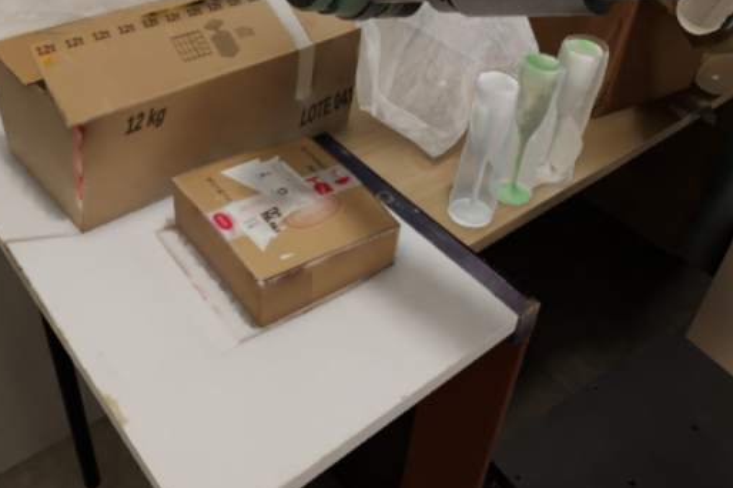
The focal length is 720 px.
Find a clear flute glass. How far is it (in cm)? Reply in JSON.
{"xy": [496, 102], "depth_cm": 84.6}
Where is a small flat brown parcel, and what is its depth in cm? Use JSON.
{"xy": [248, 209], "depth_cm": 80.0}
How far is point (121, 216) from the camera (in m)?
0.87
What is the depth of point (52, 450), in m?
1.48
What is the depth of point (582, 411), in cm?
129.7
